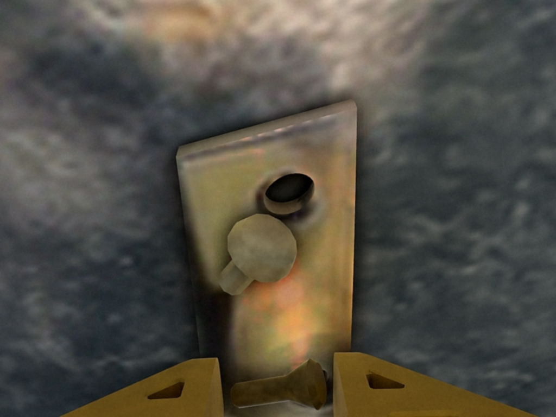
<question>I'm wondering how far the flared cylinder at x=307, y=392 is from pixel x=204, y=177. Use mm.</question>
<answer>Roughly 36 millimetres.</answer>
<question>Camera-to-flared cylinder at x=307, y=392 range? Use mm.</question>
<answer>Roughly 90 millimetres.</answer>
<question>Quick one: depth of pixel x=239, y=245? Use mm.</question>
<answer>Roughly 83 millimetres.</answer>
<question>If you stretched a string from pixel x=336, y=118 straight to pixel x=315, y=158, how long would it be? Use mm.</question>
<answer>Roughly 7 millimetres.</answer>
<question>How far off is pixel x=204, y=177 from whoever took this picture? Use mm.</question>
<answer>Roughly 87 millimetres.</answer>
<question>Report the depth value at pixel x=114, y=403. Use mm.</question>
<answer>Roughly 76 millimetres.</answer>
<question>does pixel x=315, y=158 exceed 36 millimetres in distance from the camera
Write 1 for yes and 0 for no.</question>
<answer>1</answer>
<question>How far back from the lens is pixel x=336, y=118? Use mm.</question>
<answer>Roughly 83 millimetres.</answer>
